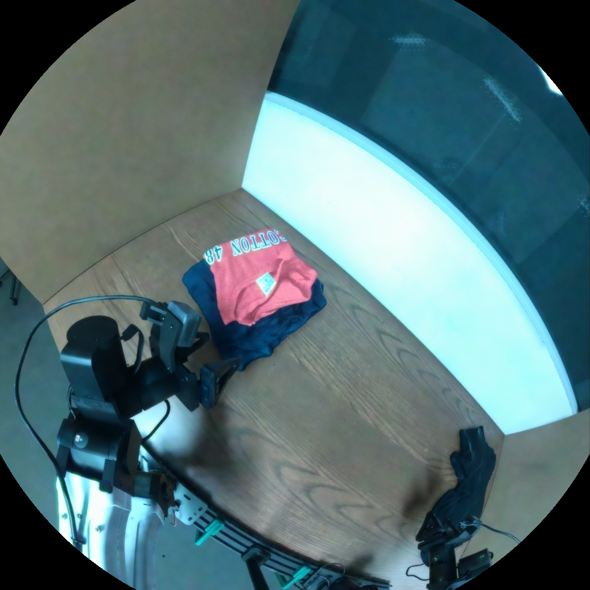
Input: Distance from camera to the surface at <459, 386> minus distance to the red shirt at <239, 271>: what is it, in cm? Tell me briefly.
Output: That's about 19.4 centimetres.
Input: If you stretched a string from the red shirt at <239, 271> straight to the surface at <459, 386>, how long would it be, in cm? Tell me briefly.
Output: Looks like 85.2 centimetres.
Input: Find the real distance, not the image one, between the surface at <328, 371> and the surface at <400, 518>. Give it in cm. Tell me briefly.
Output: My estimate is 50.2 centimetres.
Input: Give the depth of the surface at <120, 314> relative to the camera. Give it in cm. Tell me briefly.
Output: Approximately 44.8 centimetres.
Input: Depth to the surface at <328, 371>, please. Give it in cm. Tell me briefly.
Output: Roughly 55.3 centimetres.
Input: So how far away from us is the surface at <506, 274> in this picture, in cm? Tell me briefly.
Output: Roughly 40.5 centimetres.
